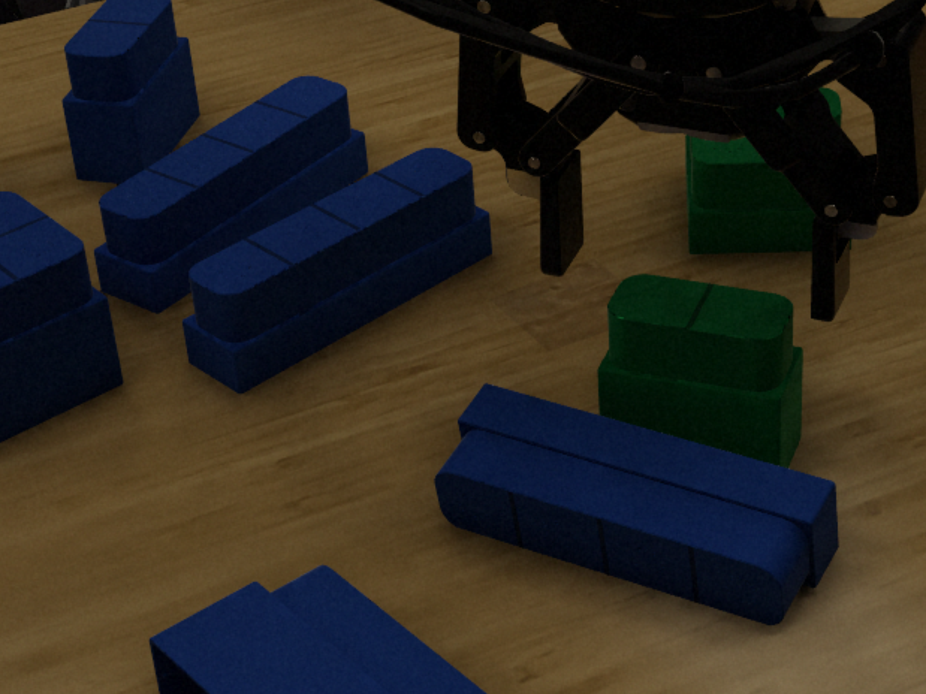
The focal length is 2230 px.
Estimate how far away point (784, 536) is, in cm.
68.2
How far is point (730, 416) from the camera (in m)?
0.73
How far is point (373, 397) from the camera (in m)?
0.80
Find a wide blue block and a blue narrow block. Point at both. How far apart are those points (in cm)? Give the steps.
Wide blue block: at (311, 688), depth ≈ 62.9 cm
Blue narrow block: at (573, 513), depth ≈ 70.0 cm
Offset across the image ≈ 8.6 cm
Depth offset = 70.0 - 62.9 = 7.1 cm
Total distance = √(offset across the image² + depth offset²) = √(8.6² + 7.1²) = 11.2 cm
